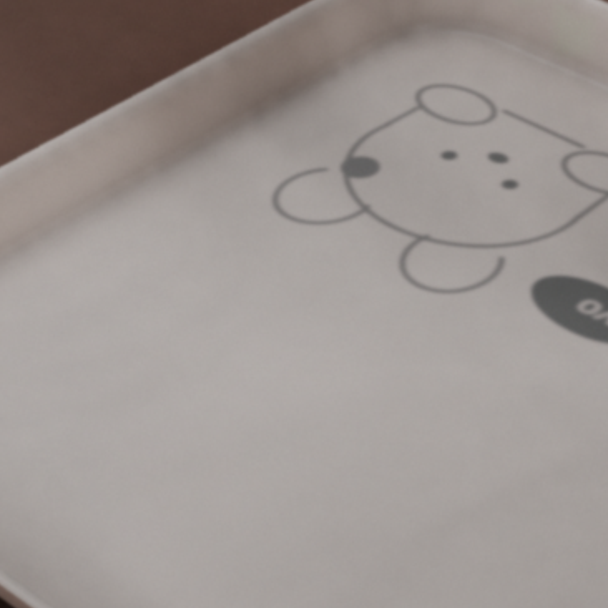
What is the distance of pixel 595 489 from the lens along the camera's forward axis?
0.445m

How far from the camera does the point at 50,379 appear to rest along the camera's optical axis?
47.7cm

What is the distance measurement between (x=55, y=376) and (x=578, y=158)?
130 mm

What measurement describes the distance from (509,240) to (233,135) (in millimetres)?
73

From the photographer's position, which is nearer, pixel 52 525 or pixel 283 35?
pixel 52 525

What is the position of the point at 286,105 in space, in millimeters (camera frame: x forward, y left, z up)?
(555, 4, 45)

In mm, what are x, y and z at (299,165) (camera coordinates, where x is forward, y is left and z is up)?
(535, 1, 30)

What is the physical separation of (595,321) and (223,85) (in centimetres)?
11.0

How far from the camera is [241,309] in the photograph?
0.493 metres

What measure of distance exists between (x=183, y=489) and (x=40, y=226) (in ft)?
0.294

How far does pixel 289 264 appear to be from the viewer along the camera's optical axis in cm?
50.5

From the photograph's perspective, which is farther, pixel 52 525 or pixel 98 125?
pixel 98 125

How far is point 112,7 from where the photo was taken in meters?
0.603

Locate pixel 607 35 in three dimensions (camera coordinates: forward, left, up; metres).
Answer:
(0.555, -0.069, 0.061)

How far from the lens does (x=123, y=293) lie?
0.499 meters

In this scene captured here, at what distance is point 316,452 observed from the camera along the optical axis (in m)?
0.456

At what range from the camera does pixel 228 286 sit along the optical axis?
50.0 centimetres

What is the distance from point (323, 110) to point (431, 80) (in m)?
0.027

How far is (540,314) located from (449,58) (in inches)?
4.00

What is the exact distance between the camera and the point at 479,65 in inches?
22.29
